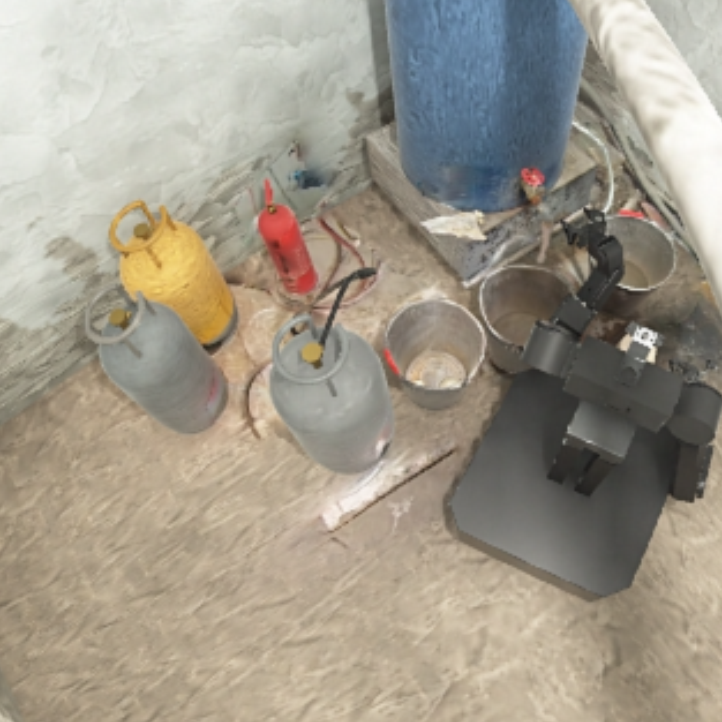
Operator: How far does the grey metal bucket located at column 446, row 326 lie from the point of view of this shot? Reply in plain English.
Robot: Measured from the camera, the grey metal bucket located at column 446, row 326 is 2.23 m away.
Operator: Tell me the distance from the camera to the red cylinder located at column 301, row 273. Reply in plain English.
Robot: In camera coordinates, the red cylinder located at column 301, row 273 has a depth of 2.45 m.
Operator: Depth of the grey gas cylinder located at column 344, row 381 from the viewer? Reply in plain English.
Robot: Looking through the camera, the grey gas cylinder located at column 344, row 381 is about 1.76 m away.
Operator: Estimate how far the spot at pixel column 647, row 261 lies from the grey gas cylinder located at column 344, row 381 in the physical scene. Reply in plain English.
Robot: The distance of the grey gas cylinder located at column 344, row 381 from the spot at pixel column 647, row 261 is about 1.33 m.
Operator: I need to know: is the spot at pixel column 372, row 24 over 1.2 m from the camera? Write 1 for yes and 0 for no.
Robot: 1
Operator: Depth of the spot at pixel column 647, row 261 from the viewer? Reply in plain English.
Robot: The depth of the spot at pixel column 647, row 261 is 2.28 m.
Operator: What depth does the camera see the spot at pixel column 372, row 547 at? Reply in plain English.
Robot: Seen from the camera, the spot at pixel column 372, row 547 lies at a depth of 2.10 m.
